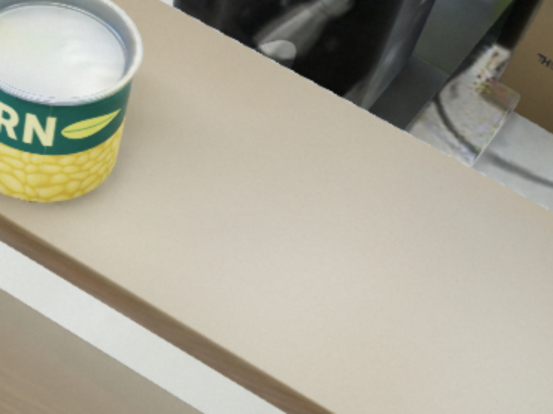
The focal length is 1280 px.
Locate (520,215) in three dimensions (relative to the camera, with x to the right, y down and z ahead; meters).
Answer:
(0.102, 0.003, 0.538)

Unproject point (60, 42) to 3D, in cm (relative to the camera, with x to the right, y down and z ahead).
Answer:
(-8.0, -6.1, 47.1)

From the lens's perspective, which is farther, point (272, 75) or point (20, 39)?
point (272, 75)

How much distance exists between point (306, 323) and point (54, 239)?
99mm

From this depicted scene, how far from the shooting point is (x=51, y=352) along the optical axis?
0.592m

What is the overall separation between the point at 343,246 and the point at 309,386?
0.227ft

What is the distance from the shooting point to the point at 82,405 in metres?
0.577

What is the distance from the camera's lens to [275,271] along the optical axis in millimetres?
487

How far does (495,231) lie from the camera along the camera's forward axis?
0.529 metres

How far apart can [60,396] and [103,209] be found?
129 millimetres

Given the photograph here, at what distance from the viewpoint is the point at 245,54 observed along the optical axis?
56.4 cm

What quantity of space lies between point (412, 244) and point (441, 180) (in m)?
0.041

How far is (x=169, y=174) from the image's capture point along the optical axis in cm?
50.7

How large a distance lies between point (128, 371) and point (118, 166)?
0.131 meters

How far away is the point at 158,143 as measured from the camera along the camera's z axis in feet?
1.695

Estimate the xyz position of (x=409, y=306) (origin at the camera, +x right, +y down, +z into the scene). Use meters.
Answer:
(0.051, 0.038, 0.492)

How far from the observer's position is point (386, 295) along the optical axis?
0.492 meters

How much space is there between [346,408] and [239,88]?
0.160m

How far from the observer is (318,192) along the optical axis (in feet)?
1.704
